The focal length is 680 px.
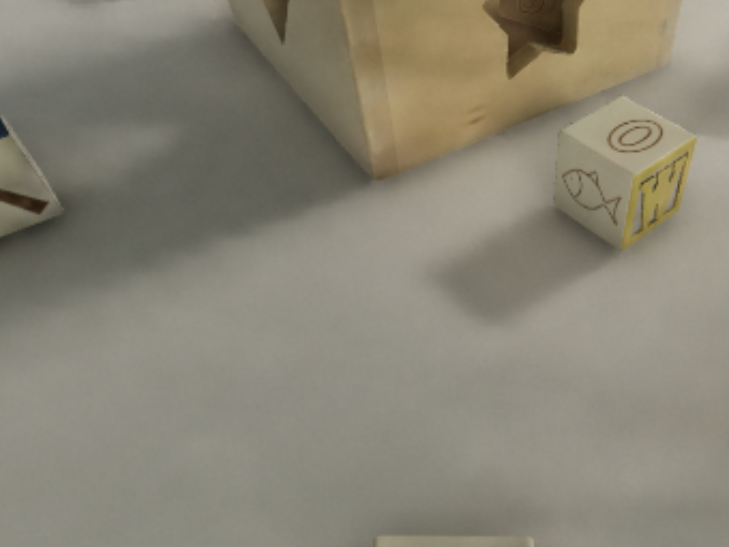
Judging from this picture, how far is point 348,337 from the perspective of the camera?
20.0 cm

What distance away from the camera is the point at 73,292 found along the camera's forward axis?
0.758 ft

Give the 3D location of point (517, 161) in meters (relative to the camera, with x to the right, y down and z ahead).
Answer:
(0.059, -0.040, 0.244)

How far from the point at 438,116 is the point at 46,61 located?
185 millimetres

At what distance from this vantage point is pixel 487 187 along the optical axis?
236 millimetres

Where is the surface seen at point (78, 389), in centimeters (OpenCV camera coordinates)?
(-7.2, 3.3, 20.4)

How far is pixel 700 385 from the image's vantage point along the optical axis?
16.7cm

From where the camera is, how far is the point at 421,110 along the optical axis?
0.235 metres

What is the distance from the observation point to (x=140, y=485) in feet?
0.587

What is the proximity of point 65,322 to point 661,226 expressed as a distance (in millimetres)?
184

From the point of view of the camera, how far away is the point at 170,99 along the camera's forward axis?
0.990 ft

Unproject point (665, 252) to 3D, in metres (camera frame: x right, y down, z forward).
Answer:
(0.098, -0.007, 0.202)

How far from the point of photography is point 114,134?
0.949 feet

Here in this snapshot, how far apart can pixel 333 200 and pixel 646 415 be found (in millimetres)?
129

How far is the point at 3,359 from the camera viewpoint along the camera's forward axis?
0.216 m
